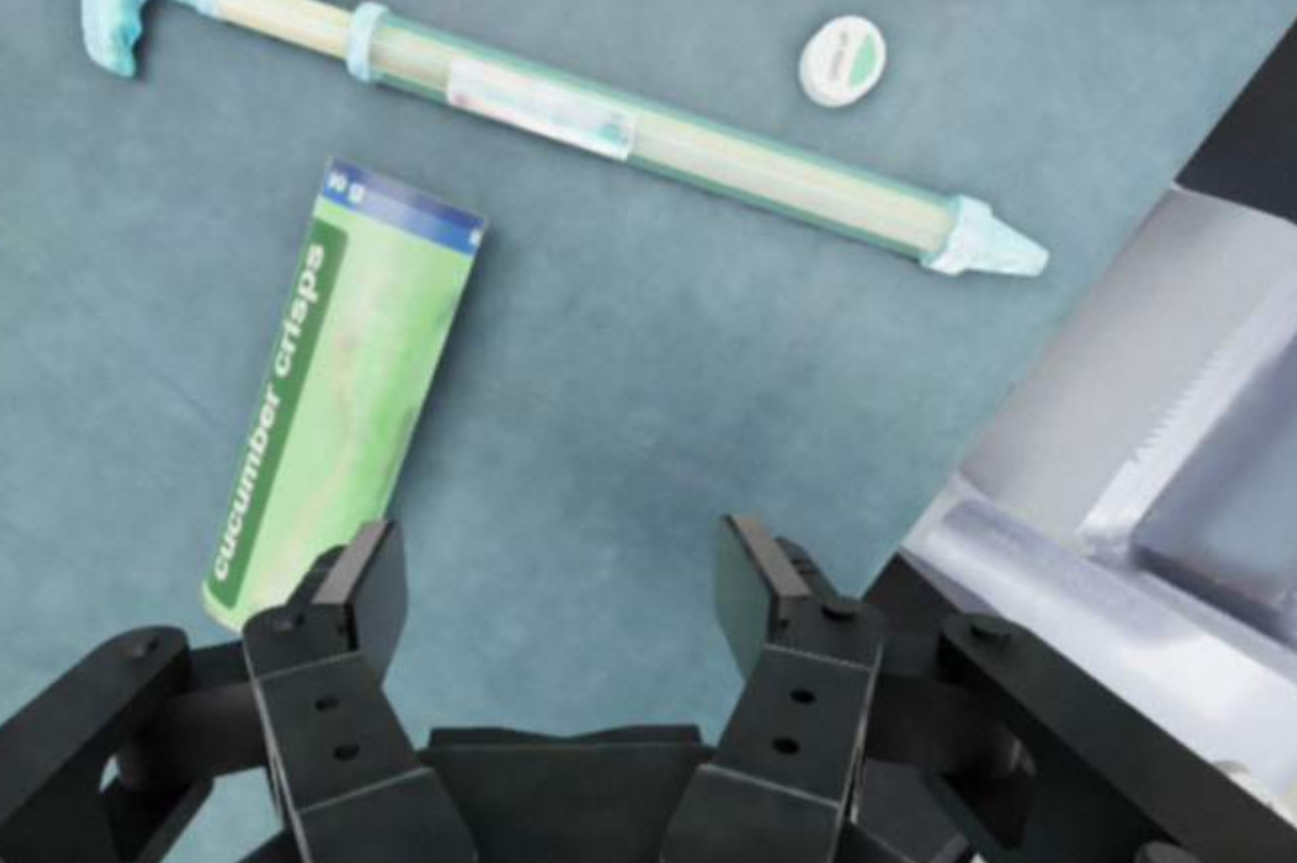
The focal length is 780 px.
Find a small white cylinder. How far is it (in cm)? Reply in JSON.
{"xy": [840, 70], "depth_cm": 31.7}
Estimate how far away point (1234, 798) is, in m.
0.08
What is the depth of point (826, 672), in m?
0.09
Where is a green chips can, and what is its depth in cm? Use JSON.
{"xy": [314, 466], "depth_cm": 31.6}
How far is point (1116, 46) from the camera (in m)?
0.32
